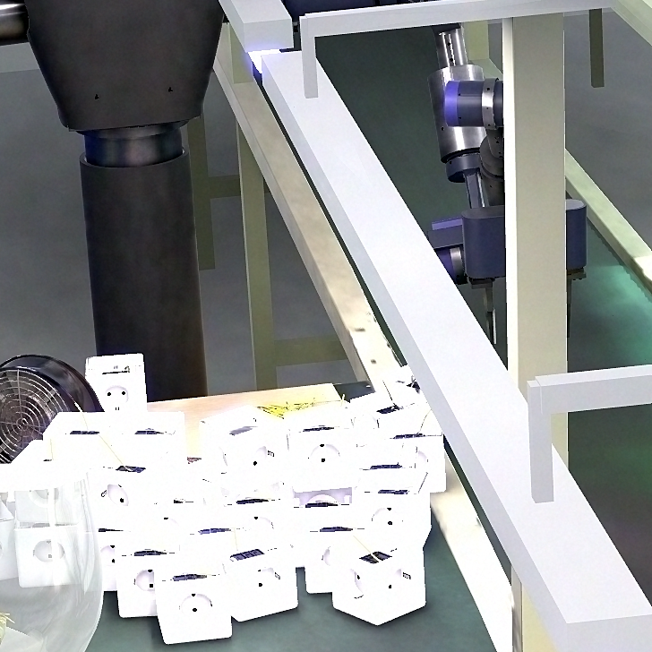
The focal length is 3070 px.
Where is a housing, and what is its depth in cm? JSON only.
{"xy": [332, 438], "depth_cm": 357.9}
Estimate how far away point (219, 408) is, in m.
4.11
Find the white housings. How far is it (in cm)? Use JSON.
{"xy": [386, 565], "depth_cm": 339.2}
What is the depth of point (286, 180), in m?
5.13
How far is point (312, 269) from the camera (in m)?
4.73
